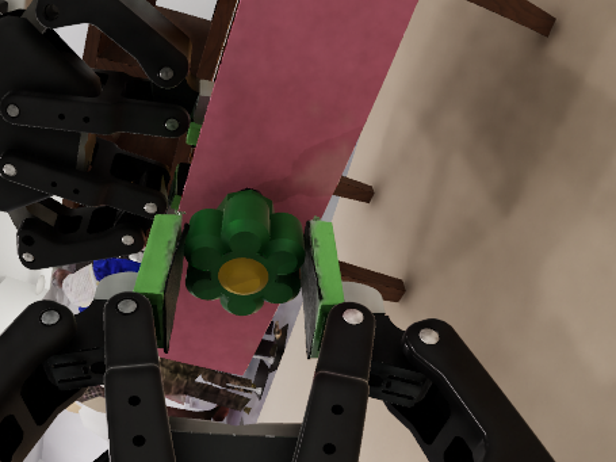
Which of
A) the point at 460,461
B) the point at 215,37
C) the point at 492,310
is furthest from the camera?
the point at 492,310

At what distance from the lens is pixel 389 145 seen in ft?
1.438

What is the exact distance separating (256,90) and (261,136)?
1.7cm

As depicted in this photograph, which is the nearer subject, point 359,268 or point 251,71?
point 251,71

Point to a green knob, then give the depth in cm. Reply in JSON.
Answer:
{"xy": [247, 243], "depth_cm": 13.8}

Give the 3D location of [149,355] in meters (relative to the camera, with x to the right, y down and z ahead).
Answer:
(-0.034, 0.028, 0.101)

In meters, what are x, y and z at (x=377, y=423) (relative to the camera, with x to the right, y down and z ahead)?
(0.050, 0.134, 0.325)

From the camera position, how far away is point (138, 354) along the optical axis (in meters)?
0.101

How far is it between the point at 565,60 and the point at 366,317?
0.193 metres

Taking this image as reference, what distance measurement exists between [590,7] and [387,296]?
22.4 centimetres

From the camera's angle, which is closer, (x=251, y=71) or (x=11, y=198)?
(x=251, y=71)

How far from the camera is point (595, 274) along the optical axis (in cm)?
18.3

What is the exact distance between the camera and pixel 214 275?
0.144m

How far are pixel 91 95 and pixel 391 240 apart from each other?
0.904ft

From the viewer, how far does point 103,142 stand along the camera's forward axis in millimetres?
190

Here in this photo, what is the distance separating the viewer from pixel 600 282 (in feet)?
0.586

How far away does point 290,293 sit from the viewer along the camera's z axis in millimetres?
151

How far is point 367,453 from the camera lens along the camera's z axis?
323 millimetres
